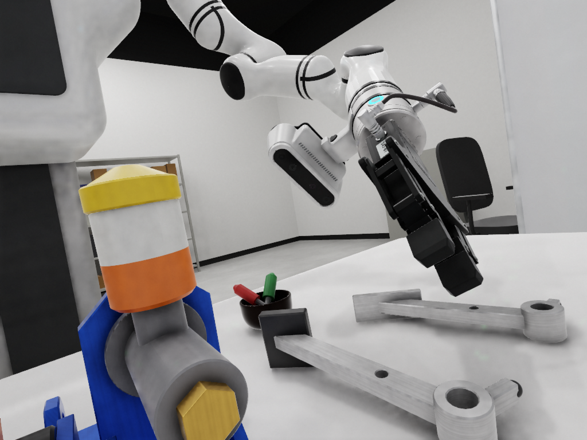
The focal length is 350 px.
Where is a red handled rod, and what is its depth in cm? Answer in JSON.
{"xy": [249, 297], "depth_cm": 33.8}
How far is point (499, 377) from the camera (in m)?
0.20
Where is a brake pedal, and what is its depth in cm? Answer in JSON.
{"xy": [284, 331], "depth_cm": 24.1}
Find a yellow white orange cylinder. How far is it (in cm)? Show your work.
Position in the image: (148, 248)
Opposite edges: (123, 165), (157, 307)
Apparent size = √((157 − 123)² + (307 − 165)²) = 146 px
True size ≈ 4.3 cm
Distance = focal length × true size ÷ apparent size = 350 × 4.3 ÷ 146 = 10.3 cm
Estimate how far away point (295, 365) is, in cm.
24.5
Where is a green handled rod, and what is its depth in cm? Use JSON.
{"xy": [272, 279], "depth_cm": 35.9}
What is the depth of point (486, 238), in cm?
59.5
